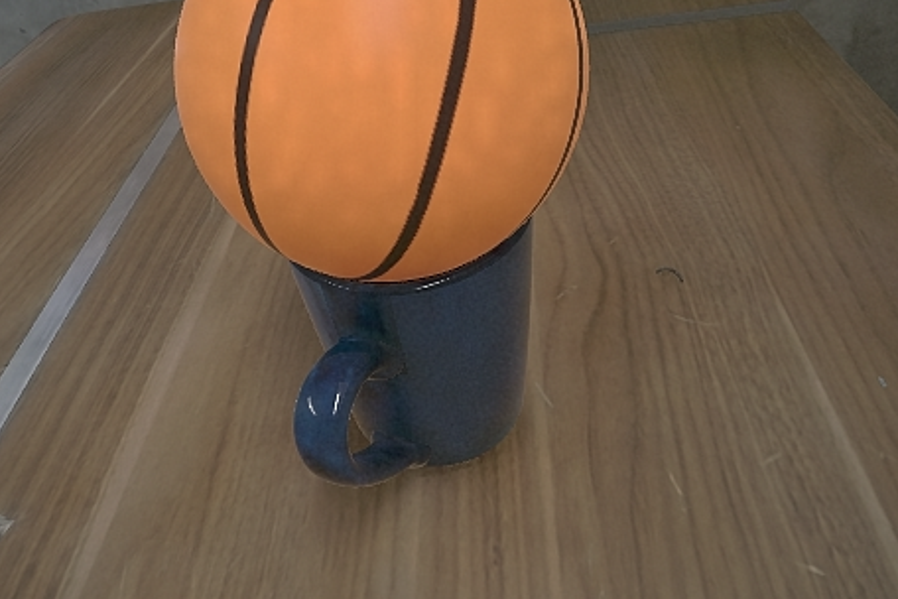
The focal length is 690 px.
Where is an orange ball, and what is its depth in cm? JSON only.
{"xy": [333, 16], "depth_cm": 14.5}
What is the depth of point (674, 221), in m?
0.359
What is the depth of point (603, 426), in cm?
27.3
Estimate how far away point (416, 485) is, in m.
0.267
